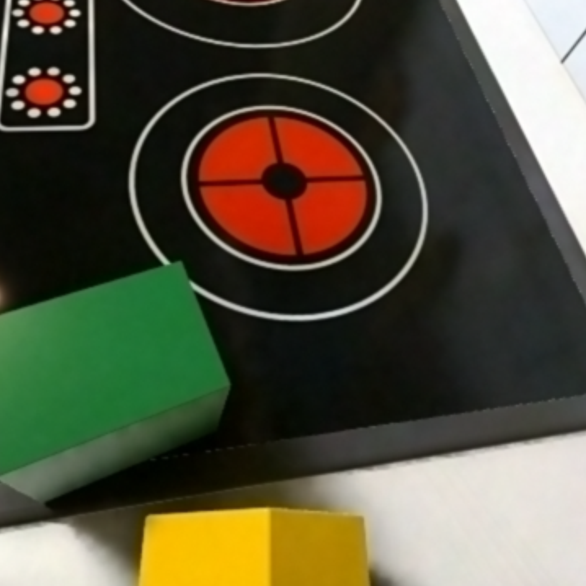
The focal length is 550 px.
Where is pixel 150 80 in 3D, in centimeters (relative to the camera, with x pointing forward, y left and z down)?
(17.2, 4.6, -7.0)

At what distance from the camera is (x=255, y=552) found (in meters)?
0.090

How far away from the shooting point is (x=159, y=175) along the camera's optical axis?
0.157 meters

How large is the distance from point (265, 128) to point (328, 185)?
2.8 cm

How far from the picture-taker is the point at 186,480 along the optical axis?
4.90 inches

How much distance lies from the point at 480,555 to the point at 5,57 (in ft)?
0.627

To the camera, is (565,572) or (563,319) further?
(563,319)

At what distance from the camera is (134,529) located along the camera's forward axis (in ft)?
0.399

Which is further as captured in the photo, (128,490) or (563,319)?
(563,319)

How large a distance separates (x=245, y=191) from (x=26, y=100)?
0.072 metres

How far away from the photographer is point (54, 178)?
15.0 centimetres

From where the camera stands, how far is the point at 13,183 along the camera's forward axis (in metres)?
0.147

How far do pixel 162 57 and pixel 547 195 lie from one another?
0.136 meters

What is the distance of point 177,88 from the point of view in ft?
0.565

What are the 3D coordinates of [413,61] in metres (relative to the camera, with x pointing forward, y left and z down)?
(0.200, -0.045, -0.088)

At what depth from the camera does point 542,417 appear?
148mm
